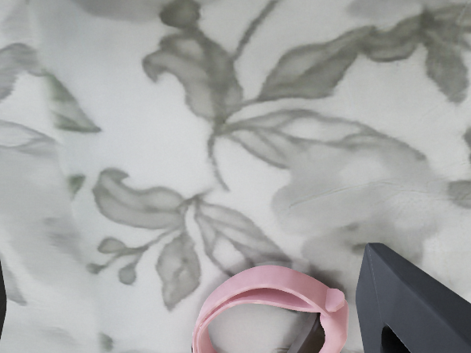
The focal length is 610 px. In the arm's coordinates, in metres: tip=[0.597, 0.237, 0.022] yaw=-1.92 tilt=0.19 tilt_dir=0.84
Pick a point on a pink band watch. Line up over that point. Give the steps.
Pink band watch: at (270, 287)
Where the gripper would land: (236, 87)
Offset right in the image ~ 0.018 m
Offset up in the image ~ -0.067 m
Image right, in the arm's axes = (cos(yaw), sin(yaw)) = (cos(-1.92), sin(-1.92)) = (-0.342, -0.940)
Image up, in the arm's axes = (-sin(yaw), cos(yaw)) = (0.940, -0.342)
Move = offset right * image right + offset up * image up = 0.018 * (-0.342, -0.940) + (-0.067) * (0.940, -0.342) = (-0.069, 0.006) m
Target = tip + move = (0.597, 0.237) + (-0.069, 0.006) = (0.528, 0.243) m
Distance to move = sqrt((-0.069)**2 + 0.006**2) = 0.069 m
Lined up before the move (within 0.02 m)? 0.069 >= 0.02, so no
